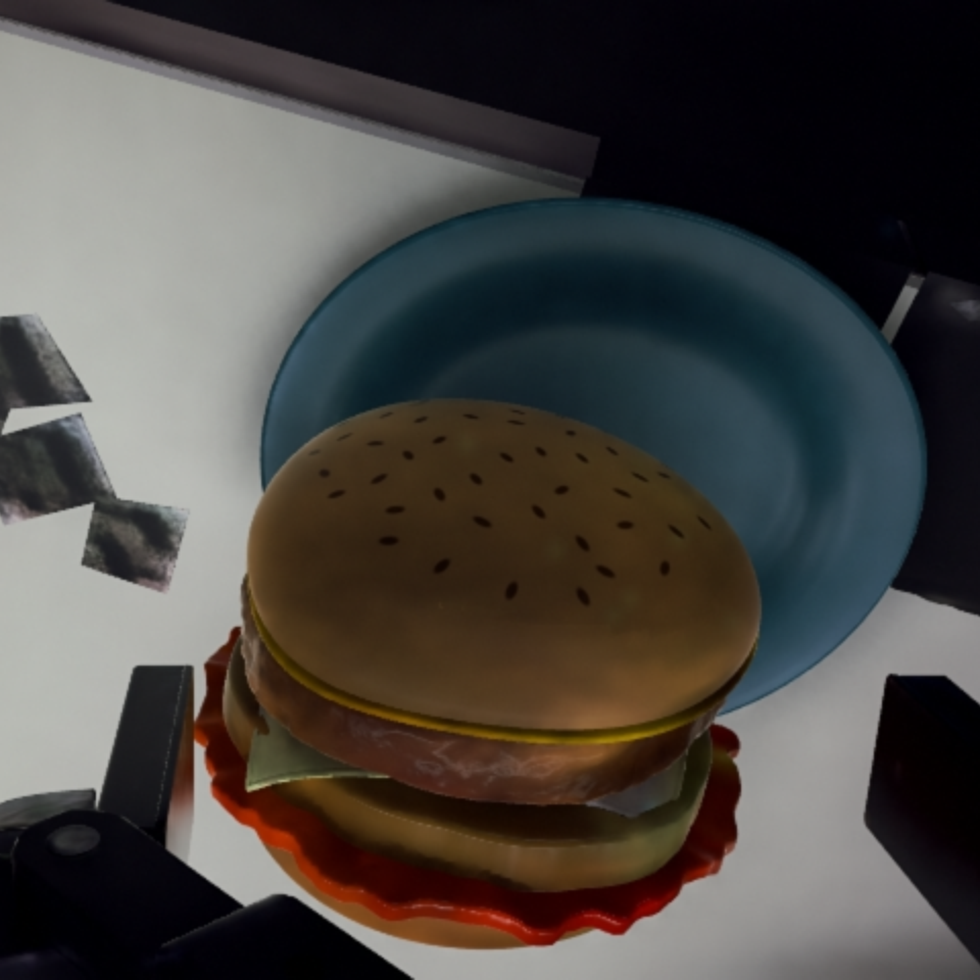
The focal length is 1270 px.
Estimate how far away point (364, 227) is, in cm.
20.1
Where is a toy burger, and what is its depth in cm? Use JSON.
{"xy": [548, 652], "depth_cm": 14.5}
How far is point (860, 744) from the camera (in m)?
0.23
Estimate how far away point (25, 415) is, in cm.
23.7
